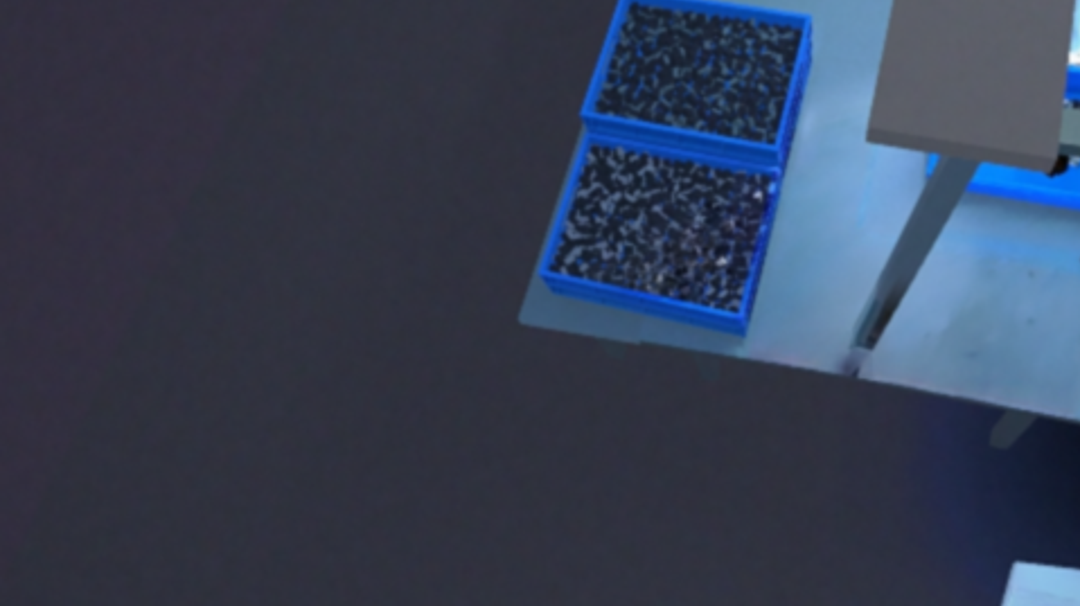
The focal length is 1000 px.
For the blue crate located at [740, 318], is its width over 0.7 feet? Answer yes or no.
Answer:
yes
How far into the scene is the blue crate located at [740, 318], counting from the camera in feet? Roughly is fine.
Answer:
Around 6 feet.
